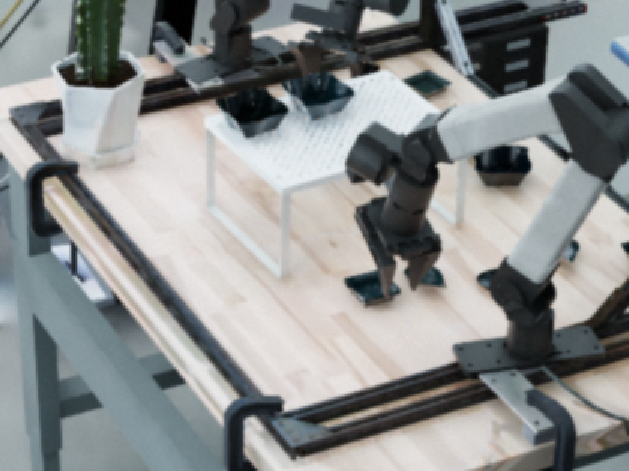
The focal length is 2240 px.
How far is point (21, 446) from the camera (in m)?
4.248
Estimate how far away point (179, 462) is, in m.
3.320
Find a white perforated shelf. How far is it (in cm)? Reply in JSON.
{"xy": [213, 122], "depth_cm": 327.0}
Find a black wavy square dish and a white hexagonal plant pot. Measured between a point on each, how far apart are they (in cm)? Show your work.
Black wavy square dish: pixel (242, 108), depth: about 327.8 cm
White hexagonal plant pot: pixel (86, 83), depth: about 340.7 cm
Difference across the image: about 24.8 cm
Depth difference = 340.7 - 327.8 = 12.9 cm
Total distance = sqrt(difference across the image^2 + depth difference^2) = sqrt(24.8^2 + 12.9^2) = 28.0 cm
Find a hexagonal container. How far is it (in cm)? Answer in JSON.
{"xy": [129, 158], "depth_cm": 346.7}
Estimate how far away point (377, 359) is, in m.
3.050
